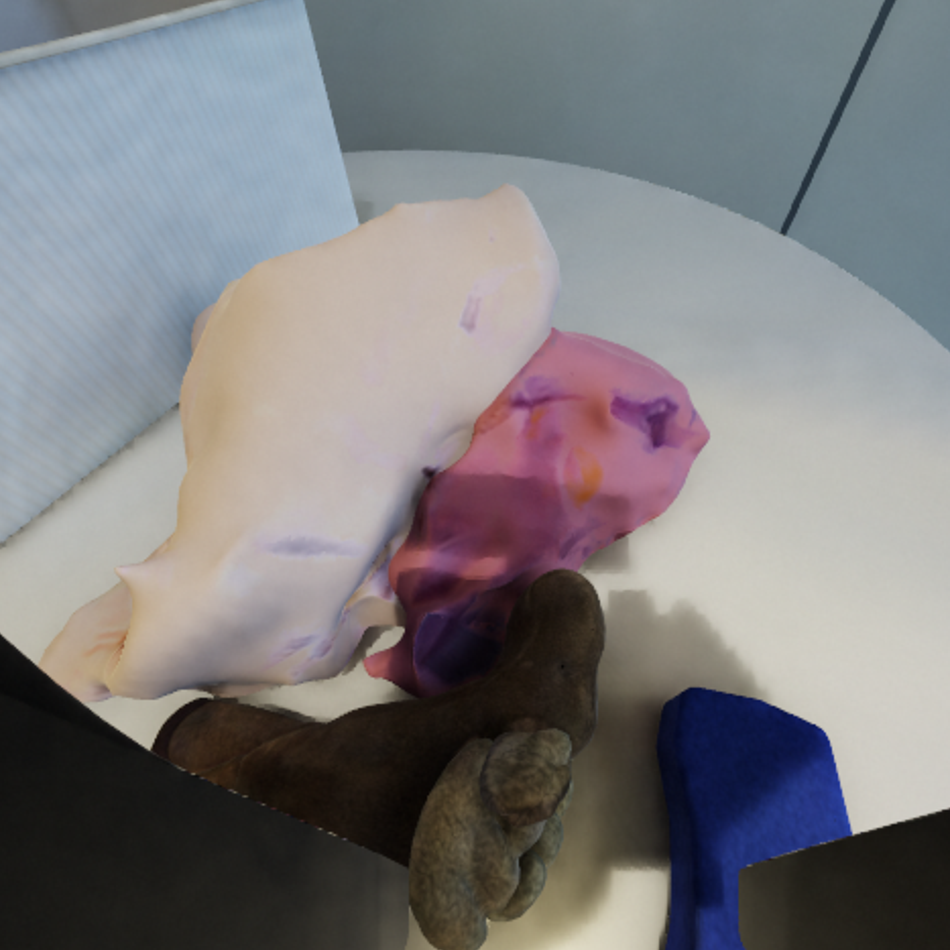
**What's the approach distance from the fingertips to the pale pink cloth at pixel [326, 361] in mm? Reply in plain English.**
90 mm.

**In its own camera frame, must the tool tip rise or drop to point straight at the pale pink cloth at pixel [326, 361]? Reply in plain English.**
Move up in the image.

**Report the horizontal and vertical correction that brings the gripper in line with the point at [902, 643]. I need it in mm. Reply in plain English.**
Needs 181 mm to the right and 7 mm up to point at the point at [902, 643].

**Please find the distance between the point at [119, 558] and the gripper's fingertips. I need it in mm. Reply in plain English.**
I estimate 289 mm.

**does the gripper need to shift left to line up with the pale pink cloth at pixel [326, 361]
Answer yes or no.**
yes

